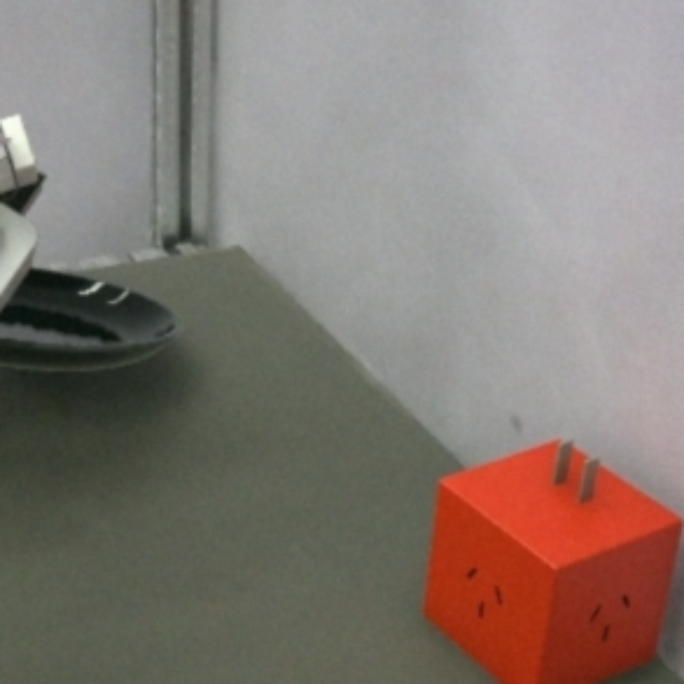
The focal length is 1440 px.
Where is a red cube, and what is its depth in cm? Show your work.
Position in the image: (542, 601)
Edge pixels: (432, 548), (667, 599)
Apparent span = √((667 − 432)² + (599 − 548)²) = 240 px
Real span ≈ 8.1 cm
Depth = focal length × real span / apparent span = 1440 × 8.1 / 240 = 48.6 cm
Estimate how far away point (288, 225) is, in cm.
77.8
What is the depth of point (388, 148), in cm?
65.6
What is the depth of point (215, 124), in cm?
85.7
